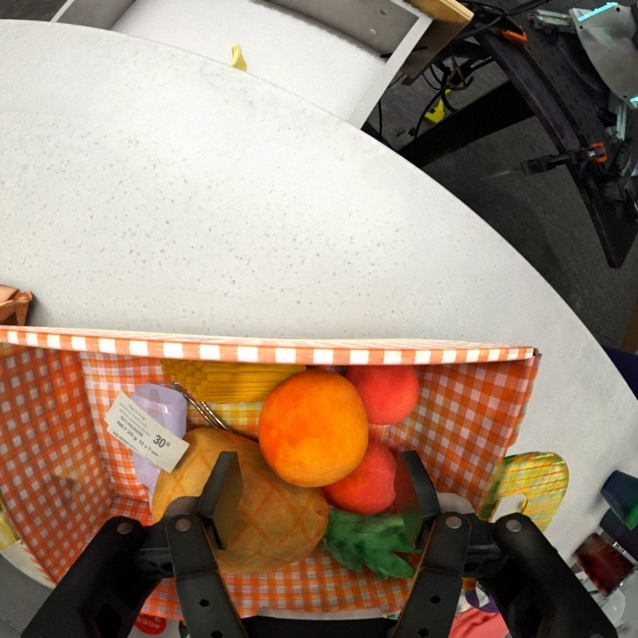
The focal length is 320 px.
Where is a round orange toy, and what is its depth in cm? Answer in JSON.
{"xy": [298, 448], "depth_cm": 12.5}
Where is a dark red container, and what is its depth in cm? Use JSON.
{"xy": [590, 546], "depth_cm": 35.2}
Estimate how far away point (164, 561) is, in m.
0.067
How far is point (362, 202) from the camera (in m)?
0.179
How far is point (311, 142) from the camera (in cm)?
16.7
